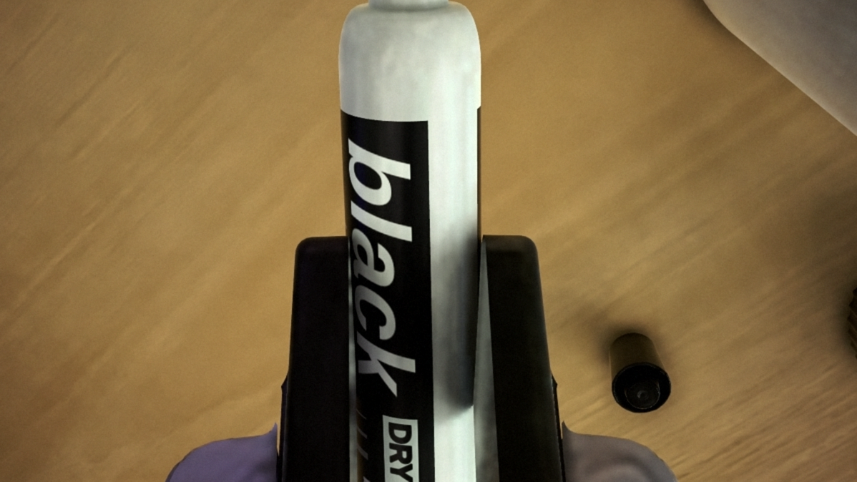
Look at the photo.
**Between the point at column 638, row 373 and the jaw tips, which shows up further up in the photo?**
The jaw tips

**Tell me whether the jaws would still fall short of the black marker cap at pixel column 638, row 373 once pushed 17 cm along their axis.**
Nope

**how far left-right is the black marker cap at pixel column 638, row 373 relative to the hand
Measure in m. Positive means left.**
-0.072

